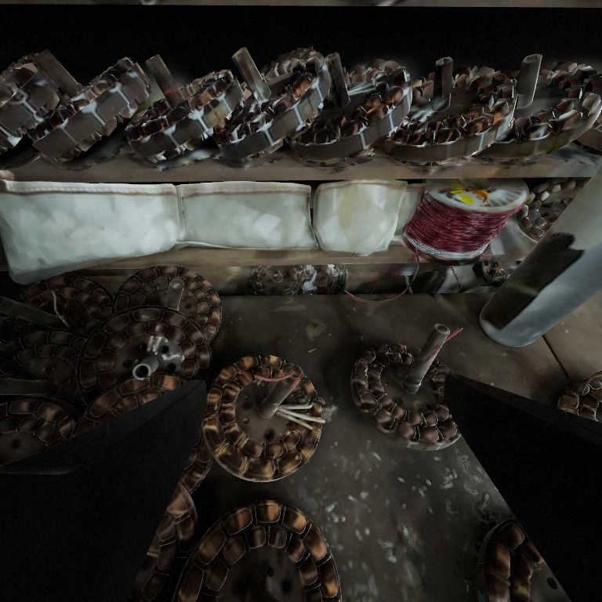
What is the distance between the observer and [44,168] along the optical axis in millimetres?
305

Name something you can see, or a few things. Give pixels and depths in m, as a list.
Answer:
- stator (391, 384): 0.346 m
- plastic bottle (565, 287): 0.311 m

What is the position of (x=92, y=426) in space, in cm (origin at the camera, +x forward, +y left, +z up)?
(28.6, 20.8, -12.5)

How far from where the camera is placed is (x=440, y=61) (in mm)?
276

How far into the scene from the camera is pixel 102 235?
37.3 centimetres

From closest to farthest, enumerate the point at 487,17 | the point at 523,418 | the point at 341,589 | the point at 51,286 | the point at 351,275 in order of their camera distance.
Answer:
1. the point at 523,418
2. the point at 341,589
3. the point at 487,17
4. the point at 51,286
5. the point at 351,275

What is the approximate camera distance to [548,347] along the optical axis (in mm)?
419

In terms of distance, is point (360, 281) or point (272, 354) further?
point (360, 281)

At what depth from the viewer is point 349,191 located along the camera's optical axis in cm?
33.5

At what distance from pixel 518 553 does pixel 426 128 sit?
40.9 centimetres

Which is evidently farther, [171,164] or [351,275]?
[351,275]

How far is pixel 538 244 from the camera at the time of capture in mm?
329

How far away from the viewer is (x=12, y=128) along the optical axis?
0.263m

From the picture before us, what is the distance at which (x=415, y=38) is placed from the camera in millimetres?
321

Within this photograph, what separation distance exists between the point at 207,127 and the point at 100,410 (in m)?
0.295

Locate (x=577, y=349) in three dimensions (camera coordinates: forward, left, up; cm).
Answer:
(41.8, -40.2, -7.0)

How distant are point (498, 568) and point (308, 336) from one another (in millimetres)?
300

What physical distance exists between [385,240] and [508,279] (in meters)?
0.168
